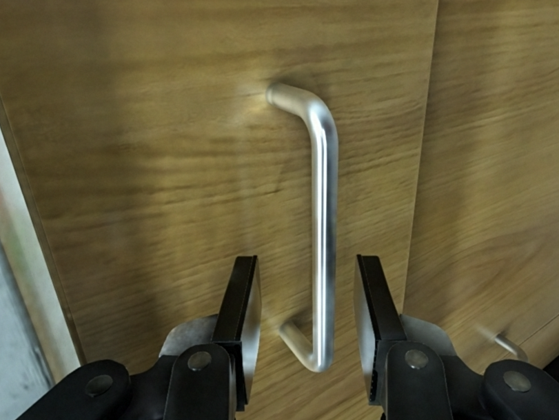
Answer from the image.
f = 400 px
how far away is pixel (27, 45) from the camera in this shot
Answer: It's roughly 95 mm from the lens.
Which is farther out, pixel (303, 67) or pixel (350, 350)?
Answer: Pixel (350, 350), it's more distant.
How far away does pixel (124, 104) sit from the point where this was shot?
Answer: That's 110 mm.
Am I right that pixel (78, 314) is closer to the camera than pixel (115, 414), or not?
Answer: no
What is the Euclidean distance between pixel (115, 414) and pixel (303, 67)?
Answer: My estimate is 107 mm.
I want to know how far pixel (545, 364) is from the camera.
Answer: I'd estimate 457 mm.
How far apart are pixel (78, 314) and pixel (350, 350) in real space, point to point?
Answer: roughly 134 mm
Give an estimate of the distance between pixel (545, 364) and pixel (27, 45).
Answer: Looks like 564 mm.
